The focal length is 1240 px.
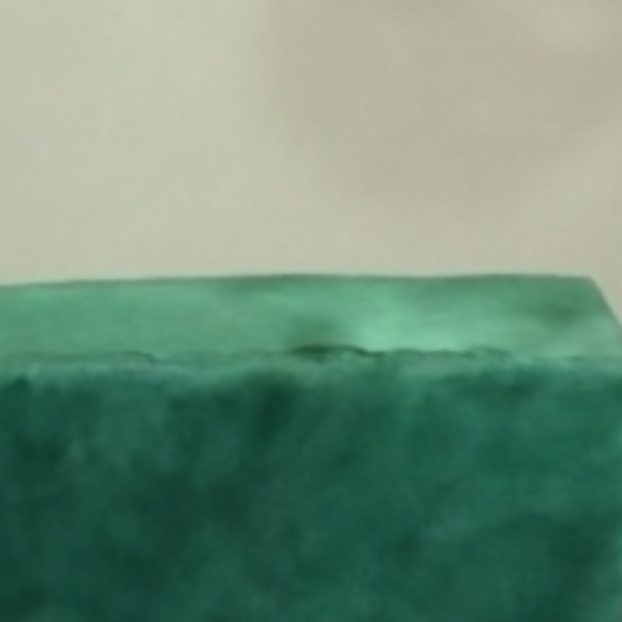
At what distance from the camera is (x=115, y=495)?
0.097 metres

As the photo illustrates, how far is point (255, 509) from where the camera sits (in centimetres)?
9.8

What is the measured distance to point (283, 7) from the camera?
23.0 cm

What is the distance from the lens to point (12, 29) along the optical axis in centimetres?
22.9

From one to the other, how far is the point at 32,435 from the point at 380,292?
32mm

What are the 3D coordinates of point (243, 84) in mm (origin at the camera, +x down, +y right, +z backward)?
(-43, -13, -234)

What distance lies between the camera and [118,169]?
0.784 ft

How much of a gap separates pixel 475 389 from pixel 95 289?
0.035m

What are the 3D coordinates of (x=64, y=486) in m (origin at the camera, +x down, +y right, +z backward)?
(0.013, -0.019, -0.097)

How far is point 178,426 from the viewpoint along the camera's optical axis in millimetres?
96

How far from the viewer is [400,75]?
23.5 cm

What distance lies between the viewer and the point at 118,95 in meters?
0.234
